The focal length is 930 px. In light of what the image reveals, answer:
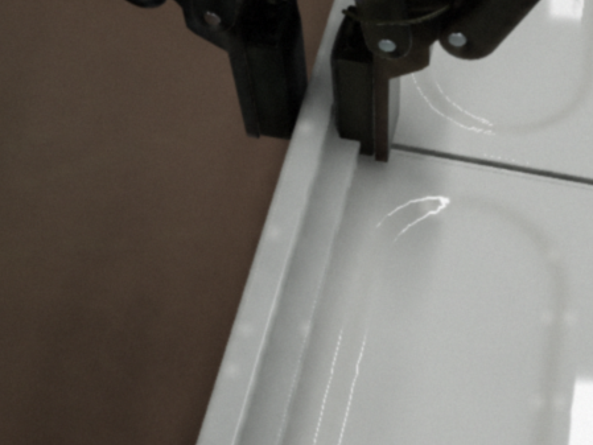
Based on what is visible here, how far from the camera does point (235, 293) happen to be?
51.5 centimetres

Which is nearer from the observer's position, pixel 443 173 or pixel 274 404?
pixel 274 404

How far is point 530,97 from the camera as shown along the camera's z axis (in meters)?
0.30

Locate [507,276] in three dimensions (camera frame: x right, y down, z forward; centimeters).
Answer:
(6.2, 1.6, 27.2)

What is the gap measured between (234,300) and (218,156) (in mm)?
97

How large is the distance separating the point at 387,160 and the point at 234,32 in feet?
0.22

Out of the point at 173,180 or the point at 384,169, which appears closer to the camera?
the point at 384,169

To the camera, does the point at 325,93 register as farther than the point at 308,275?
Yes

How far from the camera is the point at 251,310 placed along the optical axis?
247mm

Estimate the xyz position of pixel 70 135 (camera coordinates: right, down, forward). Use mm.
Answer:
(-140, -54, 577)

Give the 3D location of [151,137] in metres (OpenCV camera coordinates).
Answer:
(-0.089, -0.052, 0.572)

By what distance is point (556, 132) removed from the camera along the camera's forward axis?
293 mm

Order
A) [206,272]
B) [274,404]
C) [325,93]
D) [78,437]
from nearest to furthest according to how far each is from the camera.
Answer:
[274,404] < [325,93] < [78,437] < [206,272]

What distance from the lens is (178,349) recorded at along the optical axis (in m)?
0.50

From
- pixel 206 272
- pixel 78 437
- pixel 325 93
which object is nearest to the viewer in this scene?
pixel 325 93

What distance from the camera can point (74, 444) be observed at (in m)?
0.48

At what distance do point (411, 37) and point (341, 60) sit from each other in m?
0.02

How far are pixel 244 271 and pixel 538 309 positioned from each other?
0.898 feet

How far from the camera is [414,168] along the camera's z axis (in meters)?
0.29

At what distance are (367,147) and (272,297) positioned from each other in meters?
0.06

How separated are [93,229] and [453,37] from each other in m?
0.36

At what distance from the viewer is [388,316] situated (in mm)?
268

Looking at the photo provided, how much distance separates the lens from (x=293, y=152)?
10.67 inches
